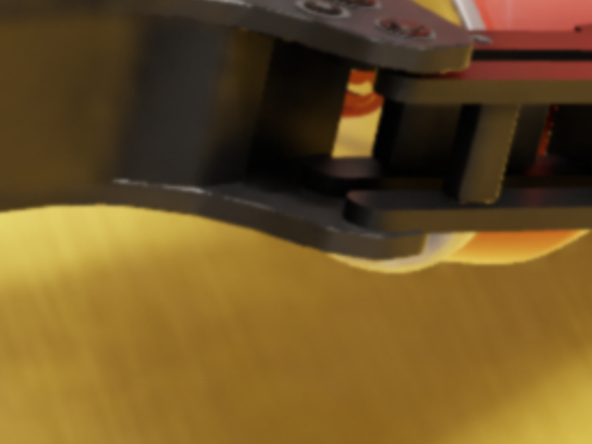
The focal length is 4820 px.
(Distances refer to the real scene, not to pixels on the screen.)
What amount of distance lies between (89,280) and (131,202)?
0.146 m

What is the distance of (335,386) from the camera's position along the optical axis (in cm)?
64.9

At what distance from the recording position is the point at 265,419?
64.4cm

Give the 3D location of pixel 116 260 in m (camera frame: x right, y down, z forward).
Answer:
(-0.025, 0.005, 0.672)

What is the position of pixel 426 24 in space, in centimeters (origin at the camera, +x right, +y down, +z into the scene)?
(1.4, -2.2, 52.6)

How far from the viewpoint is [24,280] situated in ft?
2.194

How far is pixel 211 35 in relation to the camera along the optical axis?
0.519 m

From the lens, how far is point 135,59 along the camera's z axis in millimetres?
517

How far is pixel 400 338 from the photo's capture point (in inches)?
25.88

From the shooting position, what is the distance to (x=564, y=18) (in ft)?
1.849

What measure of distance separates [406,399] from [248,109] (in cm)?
12.7

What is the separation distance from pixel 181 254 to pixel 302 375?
32 millimetres

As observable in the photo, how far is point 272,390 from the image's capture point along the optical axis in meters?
0.648

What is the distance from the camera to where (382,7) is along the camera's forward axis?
1.735 ft

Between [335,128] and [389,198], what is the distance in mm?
22

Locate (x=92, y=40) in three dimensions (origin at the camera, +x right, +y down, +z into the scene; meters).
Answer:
(-0.022, -0.019, 0.513)

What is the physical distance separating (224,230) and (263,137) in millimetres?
139

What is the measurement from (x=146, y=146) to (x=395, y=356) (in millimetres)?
138
